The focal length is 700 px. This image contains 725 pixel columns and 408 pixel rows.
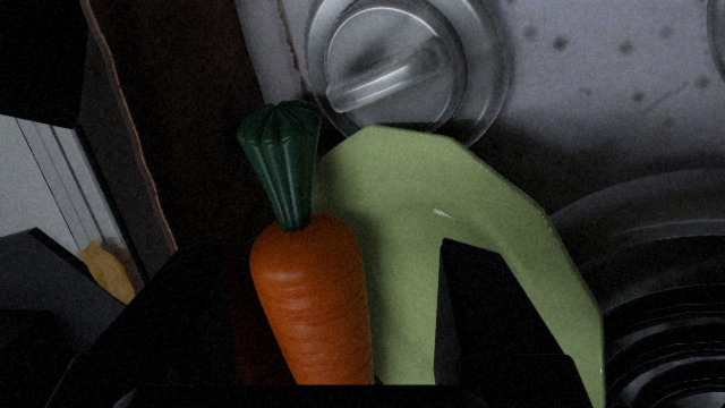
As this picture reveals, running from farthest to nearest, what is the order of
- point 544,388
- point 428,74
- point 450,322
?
point 428,74, point 450,322, point 544,388

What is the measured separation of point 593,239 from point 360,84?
6.3 centimetres

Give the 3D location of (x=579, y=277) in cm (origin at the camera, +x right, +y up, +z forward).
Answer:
(4.3, -1.5, 14.0)

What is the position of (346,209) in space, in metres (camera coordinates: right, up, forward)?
(-0.004, -0.001, 0.191)

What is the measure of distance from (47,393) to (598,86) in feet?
0.67

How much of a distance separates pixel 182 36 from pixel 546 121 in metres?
0.09

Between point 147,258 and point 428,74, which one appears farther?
point 147,258

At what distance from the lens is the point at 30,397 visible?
0.764 feet

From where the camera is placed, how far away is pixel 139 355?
93mm

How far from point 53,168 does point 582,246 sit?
157 mm

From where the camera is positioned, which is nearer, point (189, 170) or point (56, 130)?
point (189, 170)

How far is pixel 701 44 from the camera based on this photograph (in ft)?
0.46

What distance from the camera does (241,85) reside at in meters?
0.18

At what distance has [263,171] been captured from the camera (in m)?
0.17

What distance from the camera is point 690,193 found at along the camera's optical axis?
0.489 ft

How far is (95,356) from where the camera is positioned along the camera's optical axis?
0.09 metres

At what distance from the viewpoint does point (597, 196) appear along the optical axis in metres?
0.16

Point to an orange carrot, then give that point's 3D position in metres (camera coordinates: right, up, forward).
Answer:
(304,279), at (-0.014, -0.019, 0.173)
